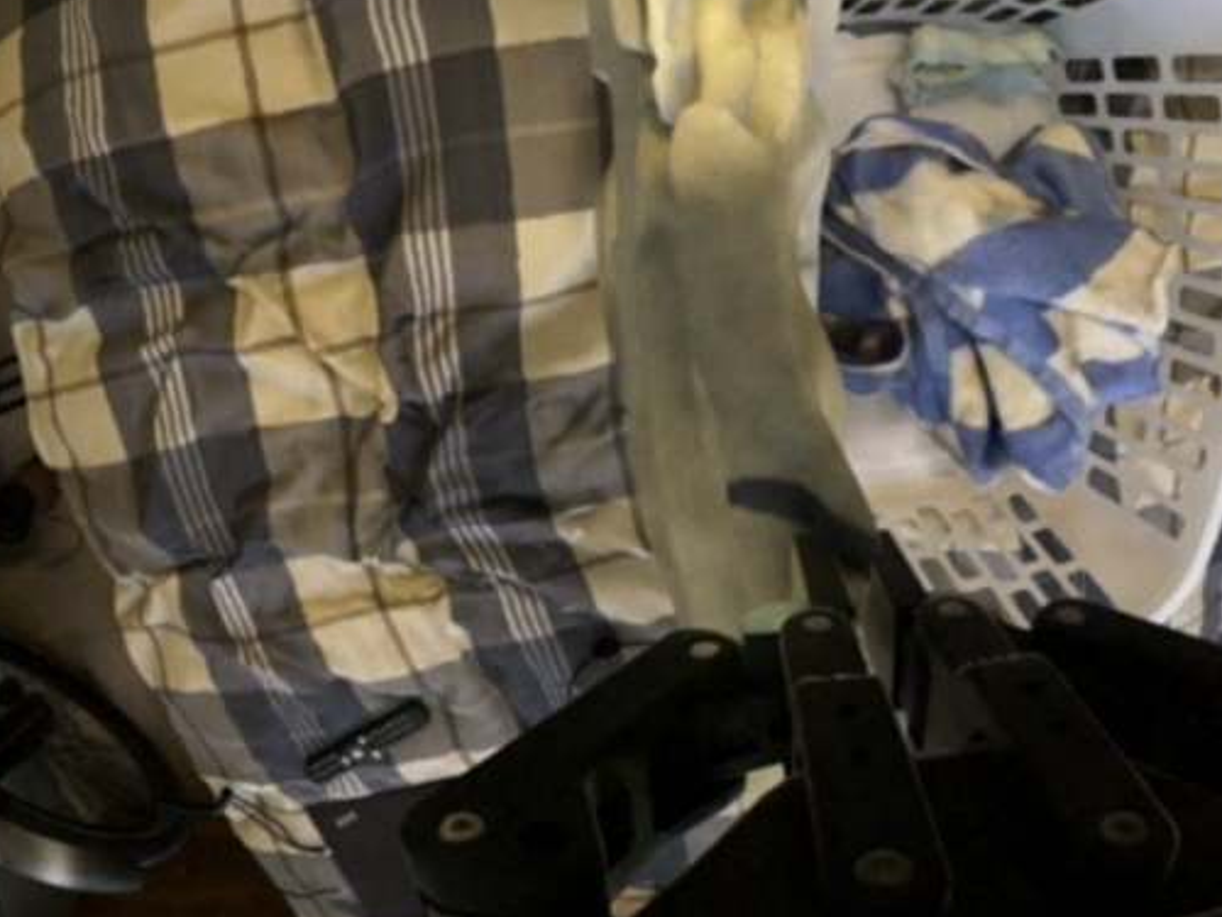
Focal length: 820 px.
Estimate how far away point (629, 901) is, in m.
0.955
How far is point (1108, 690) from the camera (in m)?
0.117
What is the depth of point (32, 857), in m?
0.801
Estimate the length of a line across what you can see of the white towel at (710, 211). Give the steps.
Real span ≈ 10.3 cm
Endpoints: (594, 222), (823, 201)
Span in pixels = √((823 − 594)² + (222 − 201)²) = 230 px
